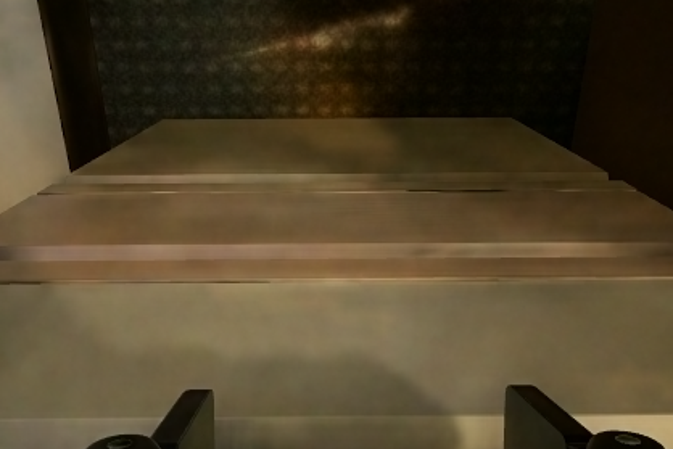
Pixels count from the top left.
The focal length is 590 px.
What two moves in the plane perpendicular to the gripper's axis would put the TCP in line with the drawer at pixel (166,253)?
Left: 91 millimeters, up: 33 millimeters
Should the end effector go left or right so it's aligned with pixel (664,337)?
Right
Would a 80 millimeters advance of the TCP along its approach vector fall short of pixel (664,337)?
No
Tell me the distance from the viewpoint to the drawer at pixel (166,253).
About 291 millimeters
